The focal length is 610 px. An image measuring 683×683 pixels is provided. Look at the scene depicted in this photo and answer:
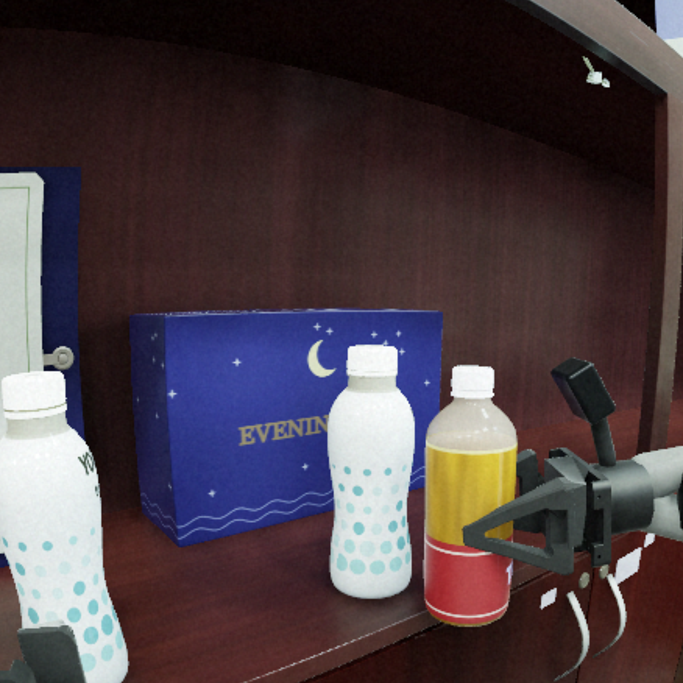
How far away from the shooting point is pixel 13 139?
586mm

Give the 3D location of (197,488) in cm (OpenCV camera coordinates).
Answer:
(-14.7, 14.2, 58.6)

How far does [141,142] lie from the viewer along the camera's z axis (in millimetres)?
672

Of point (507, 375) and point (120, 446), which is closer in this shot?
point (120, 446)

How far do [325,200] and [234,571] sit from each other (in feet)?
1.663

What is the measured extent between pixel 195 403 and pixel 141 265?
0.205 metres

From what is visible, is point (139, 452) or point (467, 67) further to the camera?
point (467, 67)

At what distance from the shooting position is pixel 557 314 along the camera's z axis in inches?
45.38

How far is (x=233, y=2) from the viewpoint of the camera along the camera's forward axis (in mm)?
577

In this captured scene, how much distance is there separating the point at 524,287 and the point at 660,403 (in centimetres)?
48.1

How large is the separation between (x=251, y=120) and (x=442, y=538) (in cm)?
58.0

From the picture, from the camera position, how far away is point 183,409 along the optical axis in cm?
57.4

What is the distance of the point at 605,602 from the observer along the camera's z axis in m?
0.625

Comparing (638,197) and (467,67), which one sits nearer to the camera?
(467,67)

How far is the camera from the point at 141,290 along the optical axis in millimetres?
689

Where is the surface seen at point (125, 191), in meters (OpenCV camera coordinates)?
(-0.252, -0.179, 0.668)

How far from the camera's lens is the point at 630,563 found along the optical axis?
65.3 centimetres
